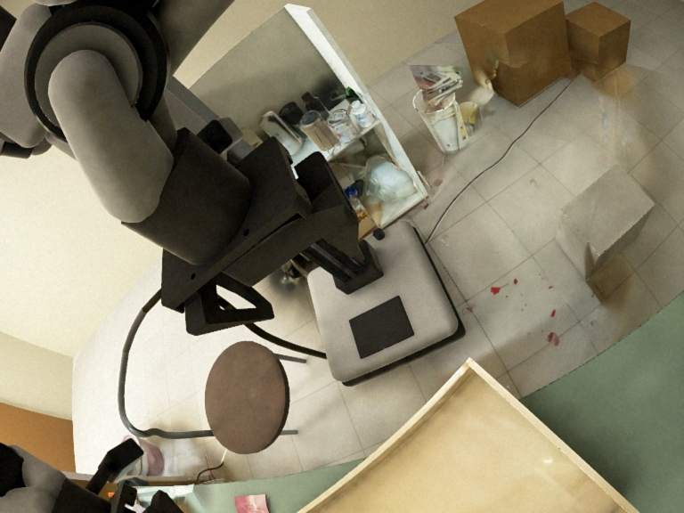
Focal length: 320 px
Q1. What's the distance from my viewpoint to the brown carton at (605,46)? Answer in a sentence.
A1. The estimated depth of the brown carton at (605,46) from the camera is 95.2 cm.

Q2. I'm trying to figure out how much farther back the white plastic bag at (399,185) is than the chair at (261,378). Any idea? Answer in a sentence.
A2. The range offset of the white plastic bag at (399,185) beyond the chair at (261,378) is 42.6 cm.

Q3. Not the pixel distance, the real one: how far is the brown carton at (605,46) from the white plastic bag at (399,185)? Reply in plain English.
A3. Straight-line distance, the brown carton at (605,46) to the white plastic bag at (399,185): 129.4 cm.

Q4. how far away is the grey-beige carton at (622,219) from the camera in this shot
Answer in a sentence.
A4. Measured from the camera, the grey-beige carton at (622,219) is 72.9 cm away.

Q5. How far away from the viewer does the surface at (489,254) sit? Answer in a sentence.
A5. From where the picture was taken, the surface at (489,254) is about 115.1 cm away.

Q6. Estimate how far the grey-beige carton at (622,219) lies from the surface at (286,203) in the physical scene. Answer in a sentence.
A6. A string stretched from the surface at (286,203) to the grey-beige carton at (622,219) would measure 106.8 cm.

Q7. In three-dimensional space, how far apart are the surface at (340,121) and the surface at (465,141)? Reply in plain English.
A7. Straight-line distance, the surface at (340,121) to the surface at (465,141): 75.3 cm.

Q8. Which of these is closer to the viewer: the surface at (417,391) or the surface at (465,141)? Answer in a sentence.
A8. Of the surface at (465,141) and the surface at (417,391), the one nearer the lens is the surface at (417,391).

